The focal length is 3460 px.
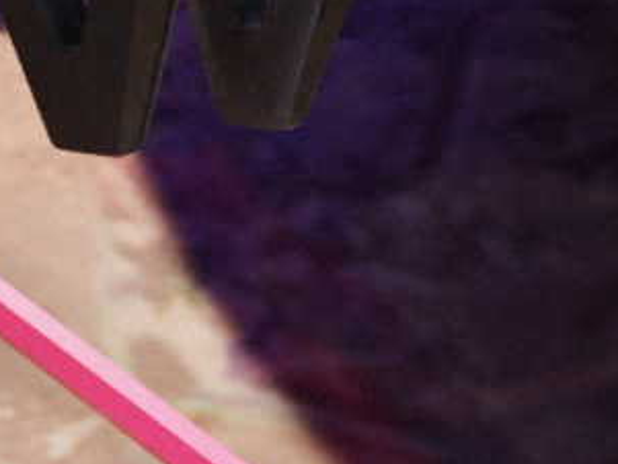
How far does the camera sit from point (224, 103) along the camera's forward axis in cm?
50.7

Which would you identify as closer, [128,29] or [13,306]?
[128,29]

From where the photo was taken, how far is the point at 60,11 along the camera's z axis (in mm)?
481

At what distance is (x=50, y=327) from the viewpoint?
51.9 cm

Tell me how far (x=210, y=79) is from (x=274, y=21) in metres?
0.017

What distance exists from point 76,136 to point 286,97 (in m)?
0.034

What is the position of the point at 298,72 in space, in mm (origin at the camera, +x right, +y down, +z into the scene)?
(-1, -23, 495)

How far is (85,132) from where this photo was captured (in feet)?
1.572

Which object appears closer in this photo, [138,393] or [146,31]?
[146,31]

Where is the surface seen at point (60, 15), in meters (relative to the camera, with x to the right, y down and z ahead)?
(-0.035, -0.030, 0.480)

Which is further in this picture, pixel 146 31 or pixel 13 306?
pixel 13 306

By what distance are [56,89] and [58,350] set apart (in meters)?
0.050

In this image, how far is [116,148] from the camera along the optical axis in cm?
47.6

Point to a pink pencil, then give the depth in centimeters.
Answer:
(159, 428), 50.2 centimeters

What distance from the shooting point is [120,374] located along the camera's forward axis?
20.09 inches

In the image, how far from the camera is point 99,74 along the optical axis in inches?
18.65

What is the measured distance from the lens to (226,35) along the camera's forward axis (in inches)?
19.85
